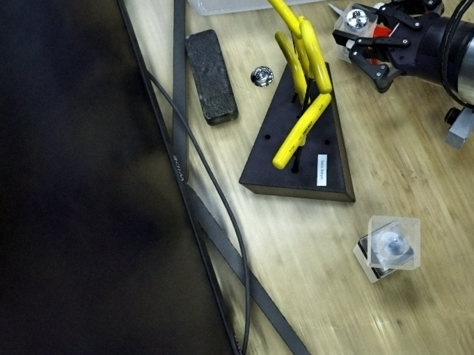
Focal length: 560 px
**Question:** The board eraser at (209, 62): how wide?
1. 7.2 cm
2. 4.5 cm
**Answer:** 2.

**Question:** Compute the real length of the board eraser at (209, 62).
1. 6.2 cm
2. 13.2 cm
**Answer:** 2.

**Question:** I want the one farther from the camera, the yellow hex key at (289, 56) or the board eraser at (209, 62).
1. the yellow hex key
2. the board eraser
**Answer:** 2.

